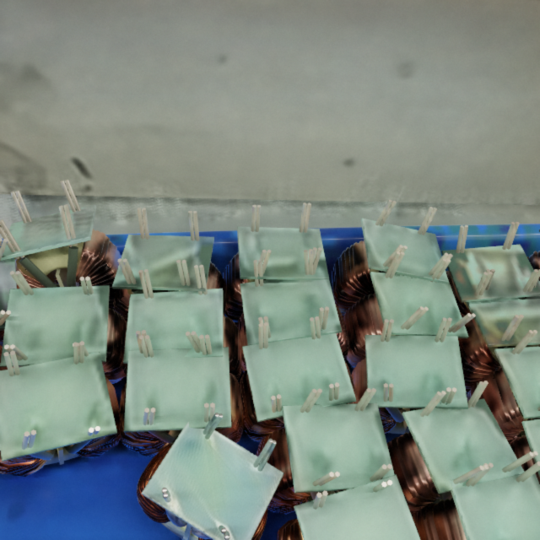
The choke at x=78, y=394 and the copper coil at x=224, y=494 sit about 56 millimetres from each other.
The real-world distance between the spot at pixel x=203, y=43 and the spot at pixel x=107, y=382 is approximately 135 millimetres.
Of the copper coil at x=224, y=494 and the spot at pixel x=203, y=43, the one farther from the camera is the spot at pixel x=203, y=43.
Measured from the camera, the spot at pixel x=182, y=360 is 215 millimetres away.
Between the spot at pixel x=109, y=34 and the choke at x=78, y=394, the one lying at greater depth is the spot at pixel x=109, y=34.
